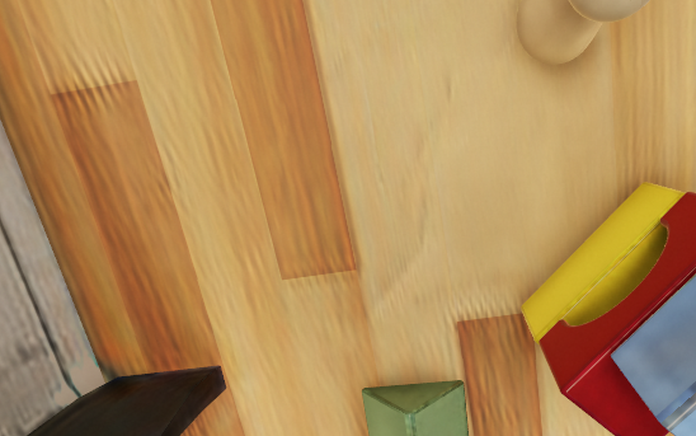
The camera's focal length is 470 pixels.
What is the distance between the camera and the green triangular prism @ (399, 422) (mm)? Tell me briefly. Somewhere near 161 millimetres.
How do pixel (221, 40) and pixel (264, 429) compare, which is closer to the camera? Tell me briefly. Should be pixel (221, 40).
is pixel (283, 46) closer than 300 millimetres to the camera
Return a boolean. True
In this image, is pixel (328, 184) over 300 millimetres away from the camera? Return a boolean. False
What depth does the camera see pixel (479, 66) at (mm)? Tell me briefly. Depth: 151 millimetres.
